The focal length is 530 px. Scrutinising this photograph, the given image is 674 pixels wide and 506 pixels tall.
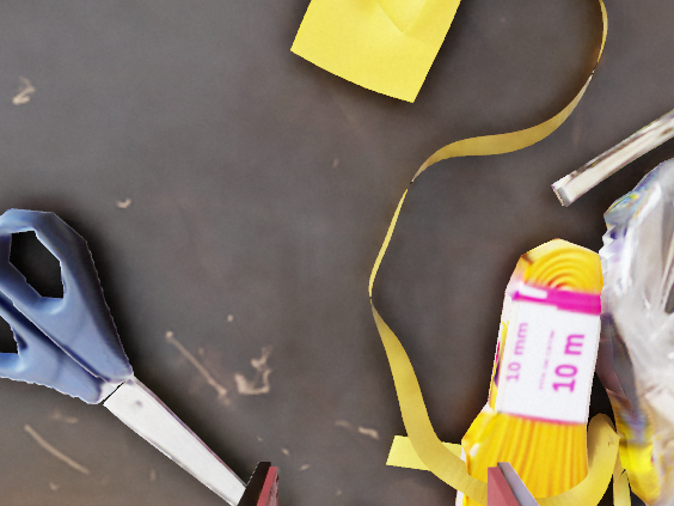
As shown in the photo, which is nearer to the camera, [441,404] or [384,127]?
[384,127]

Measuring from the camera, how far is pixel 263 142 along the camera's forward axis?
6.35 inches

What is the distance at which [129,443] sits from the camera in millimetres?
187

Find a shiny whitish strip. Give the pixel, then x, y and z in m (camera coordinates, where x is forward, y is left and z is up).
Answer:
(584, 175), at (0.159, -0.076, 0.024)

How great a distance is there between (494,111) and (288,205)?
0.069 m

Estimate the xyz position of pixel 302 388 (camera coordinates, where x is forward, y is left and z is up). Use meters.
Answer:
(0.181, 0.011, -0.045)

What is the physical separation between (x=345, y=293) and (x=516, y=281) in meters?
0.054

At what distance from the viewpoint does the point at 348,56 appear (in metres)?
0.148

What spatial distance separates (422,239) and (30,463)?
0.499 feet

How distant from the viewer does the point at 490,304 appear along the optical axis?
173 millimetres

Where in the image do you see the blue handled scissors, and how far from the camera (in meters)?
(85,355), 0.169 meters

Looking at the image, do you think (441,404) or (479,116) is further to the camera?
(441,404)

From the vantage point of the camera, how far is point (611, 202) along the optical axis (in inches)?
6.46

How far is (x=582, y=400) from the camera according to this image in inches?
6.70

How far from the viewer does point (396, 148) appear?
16.1cm

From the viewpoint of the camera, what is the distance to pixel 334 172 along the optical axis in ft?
0.536

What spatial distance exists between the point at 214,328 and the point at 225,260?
0.91 inches

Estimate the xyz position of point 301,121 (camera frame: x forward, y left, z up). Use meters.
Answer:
(0.160, 0.011, 0.040)
